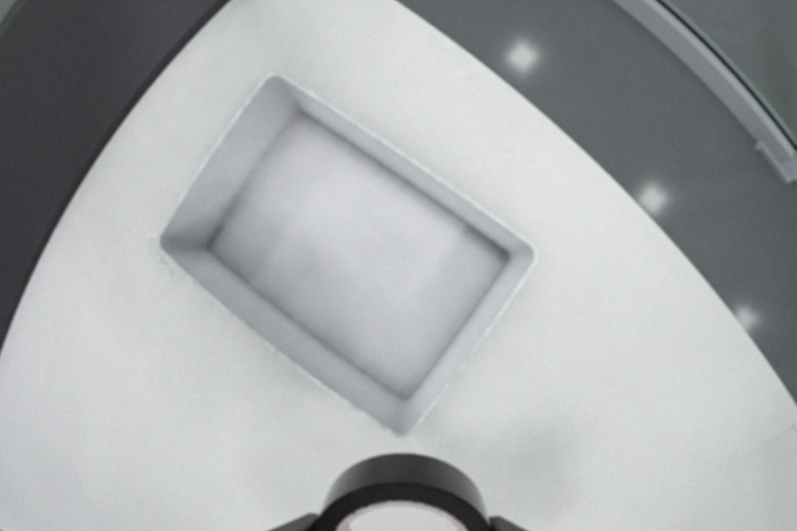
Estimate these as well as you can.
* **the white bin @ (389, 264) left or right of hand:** left
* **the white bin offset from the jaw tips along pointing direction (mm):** 113
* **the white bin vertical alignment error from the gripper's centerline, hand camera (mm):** 80 up
